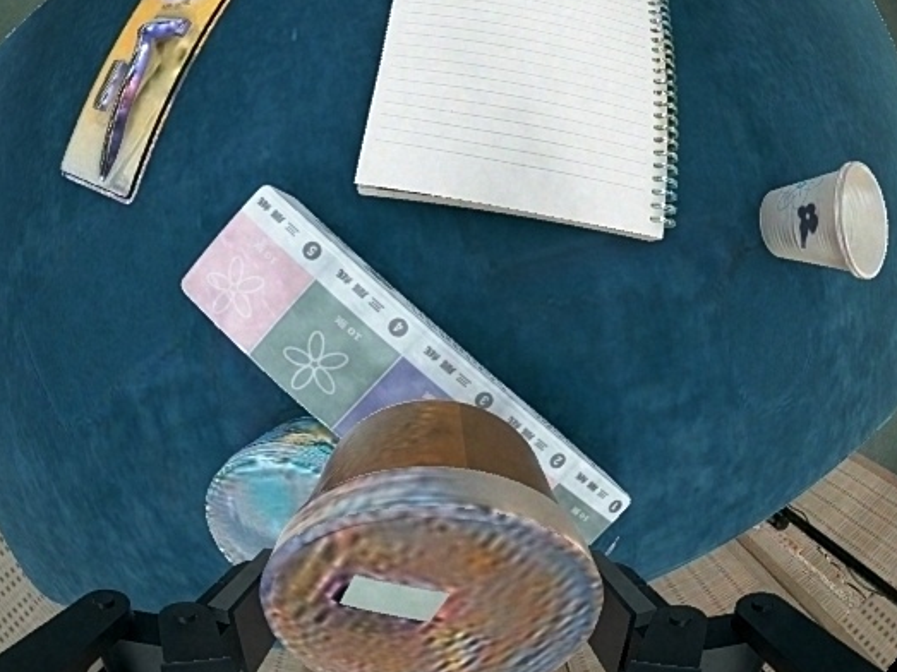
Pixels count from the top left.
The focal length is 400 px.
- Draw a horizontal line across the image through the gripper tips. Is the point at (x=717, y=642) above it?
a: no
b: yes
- a
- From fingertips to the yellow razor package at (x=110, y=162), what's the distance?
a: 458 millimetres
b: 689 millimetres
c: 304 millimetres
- c
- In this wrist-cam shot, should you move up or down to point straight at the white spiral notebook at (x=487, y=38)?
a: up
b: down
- a
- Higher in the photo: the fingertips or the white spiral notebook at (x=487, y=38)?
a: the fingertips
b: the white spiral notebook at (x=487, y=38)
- b
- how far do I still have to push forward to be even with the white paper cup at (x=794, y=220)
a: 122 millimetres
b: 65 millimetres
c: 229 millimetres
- b
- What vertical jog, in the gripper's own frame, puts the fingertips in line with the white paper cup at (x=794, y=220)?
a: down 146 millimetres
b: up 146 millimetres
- b
